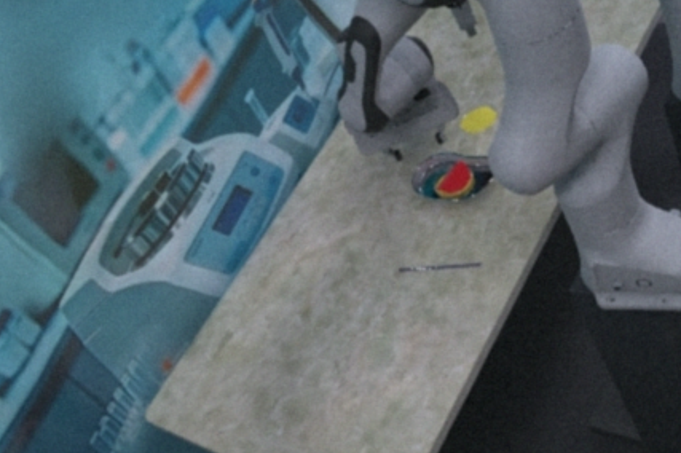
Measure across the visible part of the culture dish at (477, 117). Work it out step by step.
True size ≈ 8.8 cm
Opposite edges: (459, 127), (496, 108)
Size in the image = √((496 − 459)² + (127 − 108)²) = 42 px
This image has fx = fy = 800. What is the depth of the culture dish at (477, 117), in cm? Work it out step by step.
Distance from the camera = focal length × true size ÷ size in the image = 800 × 8.8 ÷ 42 = 167.6 cm
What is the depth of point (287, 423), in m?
1.509
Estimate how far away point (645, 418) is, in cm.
159.1
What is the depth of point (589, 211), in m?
1.182
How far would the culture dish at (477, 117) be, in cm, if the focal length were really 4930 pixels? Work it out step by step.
Distance from the camera = focal length × true size ÷ size in the image = 4930 × 8.8 ÷ 42 = 1033.0 cm
